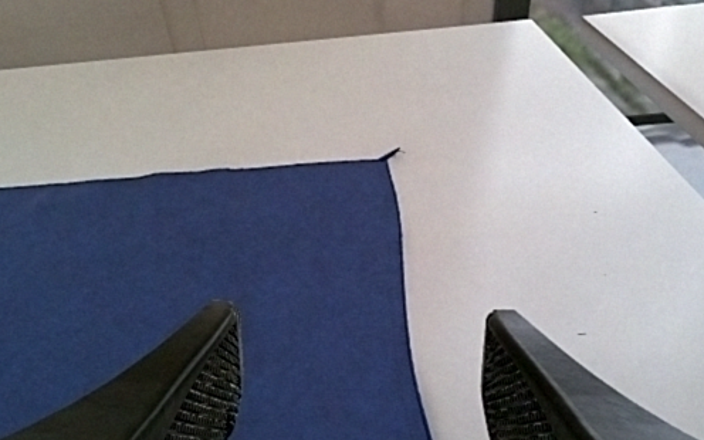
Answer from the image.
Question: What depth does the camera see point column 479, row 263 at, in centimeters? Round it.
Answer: 38 centimeters

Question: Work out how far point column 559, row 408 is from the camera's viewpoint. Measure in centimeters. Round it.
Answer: 8 centimeters

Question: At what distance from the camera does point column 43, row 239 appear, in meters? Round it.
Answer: 0.43 meters

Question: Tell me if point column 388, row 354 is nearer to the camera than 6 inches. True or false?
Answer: false

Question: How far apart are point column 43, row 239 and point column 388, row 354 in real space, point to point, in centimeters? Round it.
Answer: 29 centimeters

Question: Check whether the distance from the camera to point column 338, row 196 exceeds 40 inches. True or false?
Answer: false

